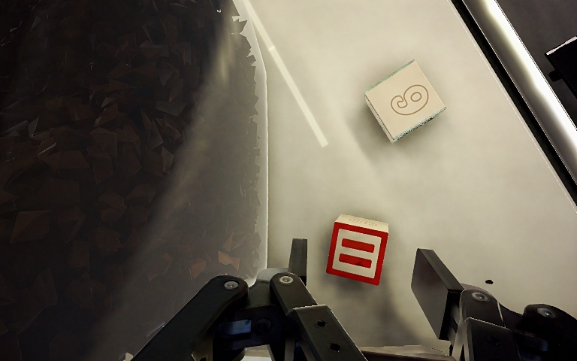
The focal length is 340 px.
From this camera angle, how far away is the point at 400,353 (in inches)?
3.69

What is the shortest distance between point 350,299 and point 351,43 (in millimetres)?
159

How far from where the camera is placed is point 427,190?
7.95 inches

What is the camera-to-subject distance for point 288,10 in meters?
0.219

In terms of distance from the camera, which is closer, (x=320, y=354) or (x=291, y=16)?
(x=320, y=354)

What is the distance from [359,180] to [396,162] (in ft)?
0.079

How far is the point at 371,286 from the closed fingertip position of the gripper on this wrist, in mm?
54

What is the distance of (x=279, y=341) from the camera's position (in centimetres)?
11.9

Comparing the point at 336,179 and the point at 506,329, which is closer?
the point at 506,329

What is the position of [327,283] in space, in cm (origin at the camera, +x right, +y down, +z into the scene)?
(2.5, 6.6, 22.0)

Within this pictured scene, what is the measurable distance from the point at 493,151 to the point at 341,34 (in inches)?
4.41

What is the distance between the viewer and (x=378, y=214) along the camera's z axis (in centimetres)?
21.0

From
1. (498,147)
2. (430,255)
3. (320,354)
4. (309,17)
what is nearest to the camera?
(320,354)

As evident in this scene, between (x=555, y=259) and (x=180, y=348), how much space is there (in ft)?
0.654

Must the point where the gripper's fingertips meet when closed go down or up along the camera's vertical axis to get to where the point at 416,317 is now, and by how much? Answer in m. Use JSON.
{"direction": "down", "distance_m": 0.043}

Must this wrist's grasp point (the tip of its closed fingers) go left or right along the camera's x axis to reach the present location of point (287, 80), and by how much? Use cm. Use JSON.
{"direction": "left", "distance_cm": 3.5}

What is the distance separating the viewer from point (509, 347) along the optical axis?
0.088 meters

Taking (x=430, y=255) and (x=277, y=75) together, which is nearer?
(x=430, y=255)

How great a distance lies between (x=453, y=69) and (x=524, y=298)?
0.134 metres

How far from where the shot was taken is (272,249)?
0.751 feet

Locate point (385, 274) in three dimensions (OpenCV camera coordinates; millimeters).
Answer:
(59, 57, 210)

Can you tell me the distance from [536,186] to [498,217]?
0.025m

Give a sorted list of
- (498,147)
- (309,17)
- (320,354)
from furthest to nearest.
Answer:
(309,17) → (498,147) → (320,354)

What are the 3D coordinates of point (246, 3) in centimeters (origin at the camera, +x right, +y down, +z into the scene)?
(-2.7, -11.6, 22.6)

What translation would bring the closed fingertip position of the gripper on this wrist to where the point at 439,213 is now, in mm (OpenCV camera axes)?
(54, -20, 32)

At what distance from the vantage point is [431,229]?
0.202 metres

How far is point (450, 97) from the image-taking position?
196 millimetres
